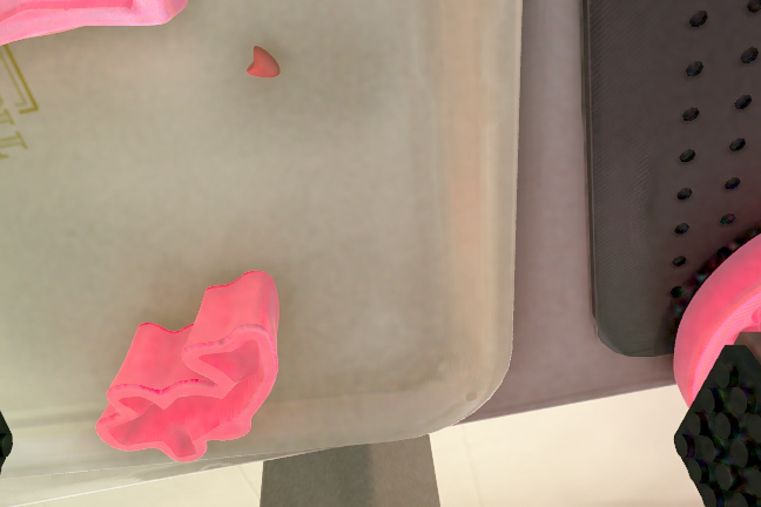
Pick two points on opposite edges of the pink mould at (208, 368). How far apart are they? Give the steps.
Physical span ~ 5.0 cm
Edges: (135, 333), (266, 396)
Apparent span = sqrt((266 - 135)**2 + (396 - 333)**2) = 145 px
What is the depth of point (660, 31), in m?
0.16
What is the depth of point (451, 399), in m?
0.23
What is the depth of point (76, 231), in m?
0.19
